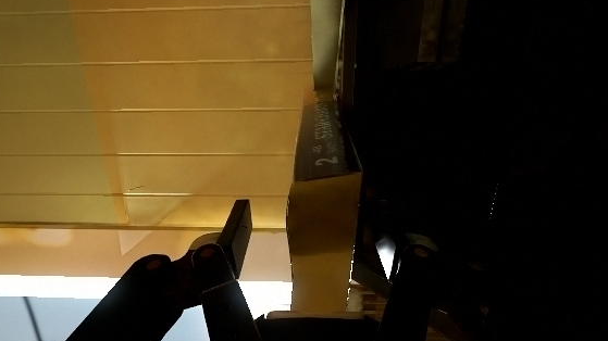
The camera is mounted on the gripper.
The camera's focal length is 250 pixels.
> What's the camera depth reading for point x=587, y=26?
9.7in
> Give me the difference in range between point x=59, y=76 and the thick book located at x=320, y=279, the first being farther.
13.3in
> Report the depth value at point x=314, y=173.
4.0in
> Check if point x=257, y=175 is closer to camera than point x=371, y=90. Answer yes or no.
no
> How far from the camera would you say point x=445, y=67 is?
10.5in
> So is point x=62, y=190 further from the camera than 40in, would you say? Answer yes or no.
no
